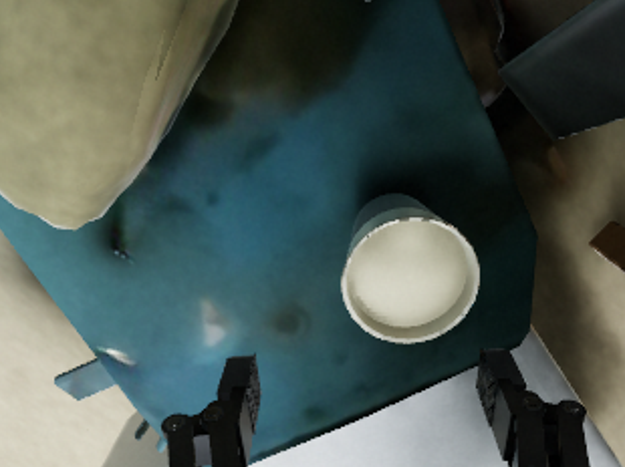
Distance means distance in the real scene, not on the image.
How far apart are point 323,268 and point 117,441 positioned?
447 millimetres

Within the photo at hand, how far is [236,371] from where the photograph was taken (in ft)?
0.512

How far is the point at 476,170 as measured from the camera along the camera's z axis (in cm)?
29.5

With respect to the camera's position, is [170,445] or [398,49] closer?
[170,445]

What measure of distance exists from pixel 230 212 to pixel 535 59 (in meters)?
0.172

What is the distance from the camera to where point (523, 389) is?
14.6 cm

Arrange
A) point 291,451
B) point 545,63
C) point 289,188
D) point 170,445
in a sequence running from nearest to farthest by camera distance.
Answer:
point 170,445 → point 545,63 → point 289,188 → point 291,451

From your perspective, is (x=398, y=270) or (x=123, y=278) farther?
(x=123, y=278)

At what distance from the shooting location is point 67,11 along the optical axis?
20.6 centimetres

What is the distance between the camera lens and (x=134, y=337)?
13.10 inches

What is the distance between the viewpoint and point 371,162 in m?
0.295

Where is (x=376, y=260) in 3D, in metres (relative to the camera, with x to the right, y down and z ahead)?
(0.029, 0.013, 0.244)

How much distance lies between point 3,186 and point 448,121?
0.211 metres

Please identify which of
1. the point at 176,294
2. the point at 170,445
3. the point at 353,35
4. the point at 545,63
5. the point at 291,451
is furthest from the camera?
the point at 291,451

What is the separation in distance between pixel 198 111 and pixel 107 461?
1.533ft

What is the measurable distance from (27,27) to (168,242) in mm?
133

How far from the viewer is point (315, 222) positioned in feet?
1.006

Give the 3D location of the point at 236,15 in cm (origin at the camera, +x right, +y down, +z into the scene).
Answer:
(-3.6, -10.5, 27.6)

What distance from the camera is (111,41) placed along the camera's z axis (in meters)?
0.210

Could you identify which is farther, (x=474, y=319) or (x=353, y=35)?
(x=474, y=319)

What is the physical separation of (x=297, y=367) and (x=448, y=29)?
0.212 meters

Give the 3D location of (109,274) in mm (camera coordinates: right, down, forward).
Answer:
(-117, 25, 320)

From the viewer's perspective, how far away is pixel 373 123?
0.289m
